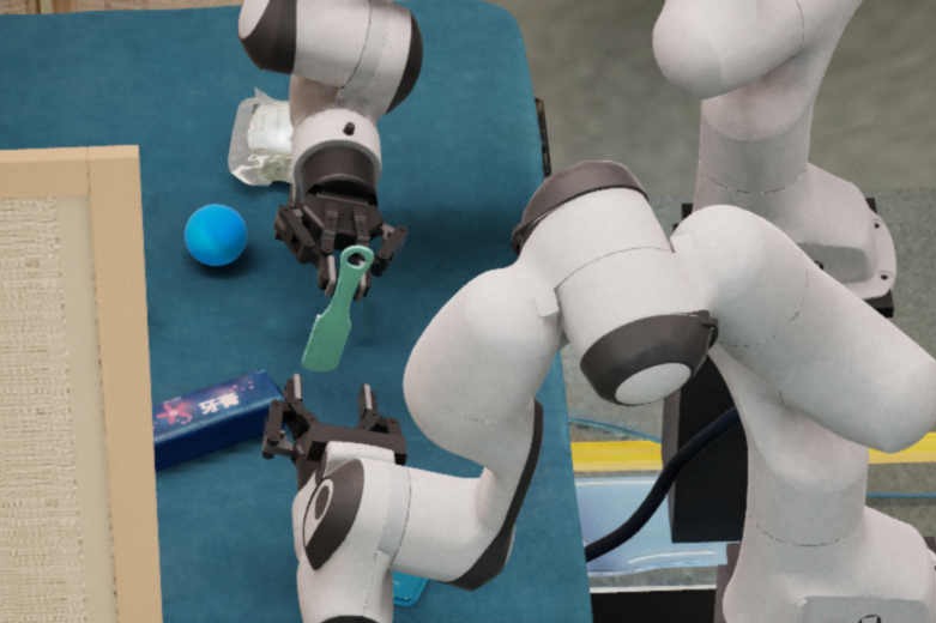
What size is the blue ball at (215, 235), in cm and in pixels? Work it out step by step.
Real span ≈ 6.4 cm
Edge pixels: (184, 235), (246, 235)
Span in pixels = 246 - 184 = 62 px
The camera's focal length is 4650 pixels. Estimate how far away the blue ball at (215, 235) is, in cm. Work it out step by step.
Distance from the camera = focal length * real span / span in pixels = 4650 * 6.4 / 62 = 480.0 cm
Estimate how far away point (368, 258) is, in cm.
445.3
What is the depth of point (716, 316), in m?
3.96
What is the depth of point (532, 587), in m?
4.47
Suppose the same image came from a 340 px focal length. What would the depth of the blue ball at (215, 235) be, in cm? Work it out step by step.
Distance from the camera = focal length * real span / span in pixels = 340 * 6.4 / 62 = 35.1 cm
